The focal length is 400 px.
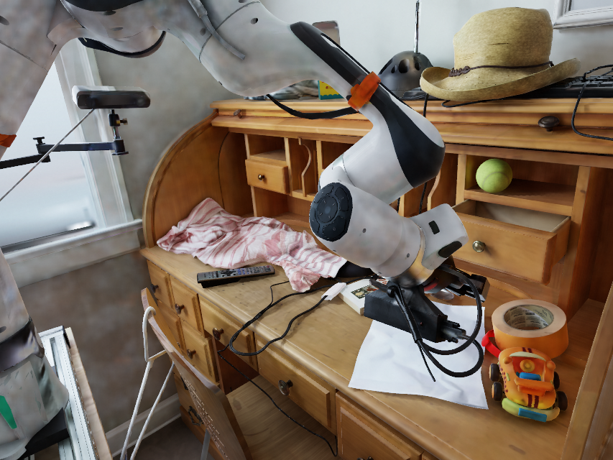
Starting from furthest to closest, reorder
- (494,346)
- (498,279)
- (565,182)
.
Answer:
(498,279), (565,182), (494,346)

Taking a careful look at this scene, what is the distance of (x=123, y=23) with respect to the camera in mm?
485

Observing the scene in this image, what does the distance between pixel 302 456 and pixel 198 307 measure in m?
0.456

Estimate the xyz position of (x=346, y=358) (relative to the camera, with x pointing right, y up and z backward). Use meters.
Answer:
(0.073, -0.231, -0.724)

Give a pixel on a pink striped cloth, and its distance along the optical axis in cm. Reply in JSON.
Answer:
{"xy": [211, 229], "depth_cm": 130.7}

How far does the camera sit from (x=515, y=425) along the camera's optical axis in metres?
0.554

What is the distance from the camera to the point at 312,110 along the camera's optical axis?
3.280 ft

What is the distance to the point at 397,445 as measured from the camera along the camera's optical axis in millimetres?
600

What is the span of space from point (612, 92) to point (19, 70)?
77.0 cm

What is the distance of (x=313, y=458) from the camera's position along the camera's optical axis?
3.153 ft

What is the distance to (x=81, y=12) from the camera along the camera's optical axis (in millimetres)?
463

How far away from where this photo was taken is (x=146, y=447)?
148.0cm

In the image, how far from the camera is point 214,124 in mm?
1344

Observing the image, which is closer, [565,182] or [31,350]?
[31,350]

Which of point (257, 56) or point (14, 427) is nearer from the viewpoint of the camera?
point (257, 56)

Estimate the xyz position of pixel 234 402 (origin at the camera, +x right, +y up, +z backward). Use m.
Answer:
(-0.197, -0.477, -1.124)

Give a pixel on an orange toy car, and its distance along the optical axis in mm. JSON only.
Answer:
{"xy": [531, 382], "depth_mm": 548}

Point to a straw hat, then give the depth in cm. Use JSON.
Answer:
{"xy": [480, 46], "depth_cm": 67.6}

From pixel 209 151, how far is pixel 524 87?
39.75 inches

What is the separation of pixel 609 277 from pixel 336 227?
0.642 meters
